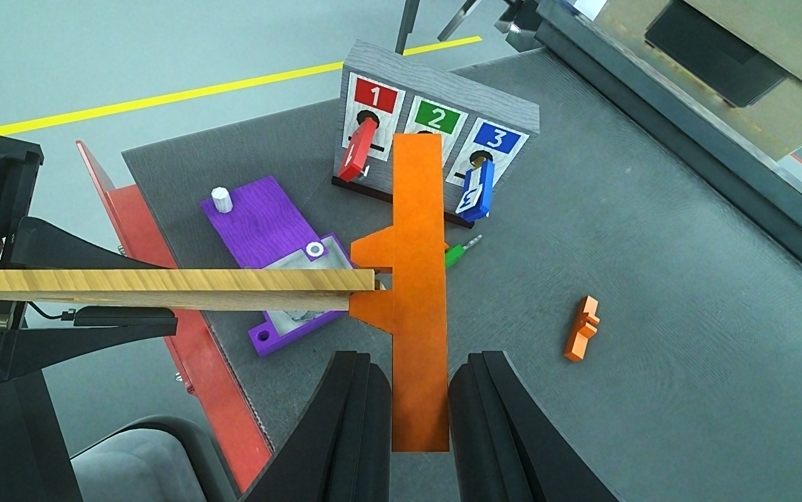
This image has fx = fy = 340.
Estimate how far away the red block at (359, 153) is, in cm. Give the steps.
Actual size ≈ 7.2 cm
Edge pixels: (350, 180), (372, 119)
Apparent size = √((372 - 350)² + (180 - 119)²) = 65 px
Depth = focal length × actual size / apparent size = 340 × 7.2 / 65 = 37.7 cm
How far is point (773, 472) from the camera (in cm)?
42.2
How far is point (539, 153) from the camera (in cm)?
63.5
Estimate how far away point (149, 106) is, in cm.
145.2
